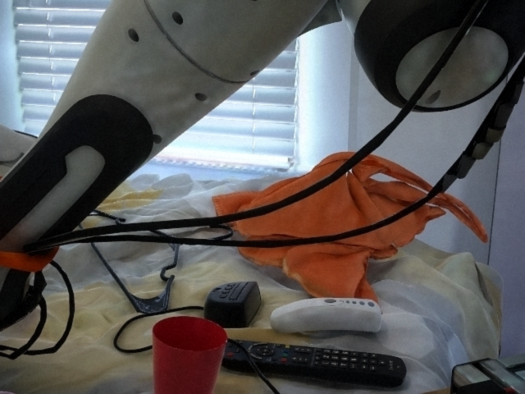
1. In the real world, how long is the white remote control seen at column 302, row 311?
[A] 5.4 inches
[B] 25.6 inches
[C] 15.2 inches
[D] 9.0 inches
[A]
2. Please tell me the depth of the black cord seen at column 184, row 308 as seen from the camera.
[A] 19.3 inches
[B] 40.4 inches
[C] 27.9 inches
[B]
